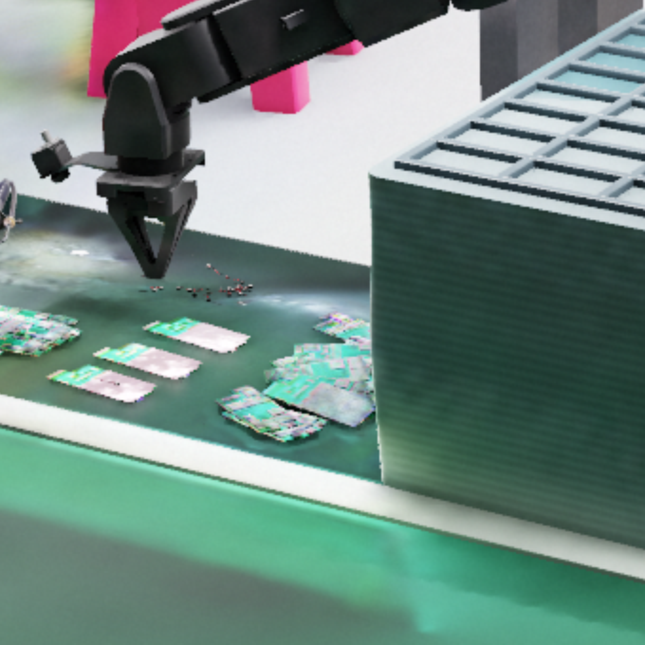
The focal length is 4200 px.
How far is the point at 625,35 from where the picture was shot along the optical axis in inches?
135.02

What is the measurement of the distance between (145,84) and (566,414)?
558 millimetres

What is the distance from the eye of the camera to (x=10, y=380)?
3.48 m

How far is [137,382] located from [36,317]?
0.17m

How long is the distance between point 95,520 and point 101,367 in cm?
29.0

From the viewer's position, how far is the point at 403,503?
127.38 inches

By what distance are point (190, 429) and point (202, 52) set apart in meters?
0.33

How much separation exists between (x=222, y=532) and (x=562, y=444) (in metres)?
0.27

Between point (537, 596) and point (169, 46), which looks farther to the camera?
point (169, 46)

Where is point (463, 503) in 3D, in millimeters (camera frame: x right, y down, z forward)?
(109, 139, 3227)

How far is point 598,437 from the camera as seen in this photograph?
3.13 m

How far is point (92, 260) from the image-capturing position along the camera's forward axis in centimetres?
372.1

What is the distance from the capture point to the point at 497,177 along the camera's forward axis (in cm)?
312.7

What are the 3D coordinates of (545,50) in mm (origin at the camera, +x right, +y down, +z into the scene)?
(215, -262, 4057)

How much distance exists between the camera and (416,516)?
3.21 metres

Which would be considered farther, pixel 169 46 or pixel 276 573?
pixel 169 46

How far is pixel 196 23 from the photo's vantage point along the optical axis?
11.428 ft

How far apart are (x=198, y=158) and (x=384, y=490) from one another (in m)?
0.45

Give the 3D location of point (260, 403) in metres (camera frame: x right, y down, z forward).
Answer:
(-0.050, 0.065, 3.401)

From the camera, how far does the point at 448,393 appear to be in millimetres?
3194
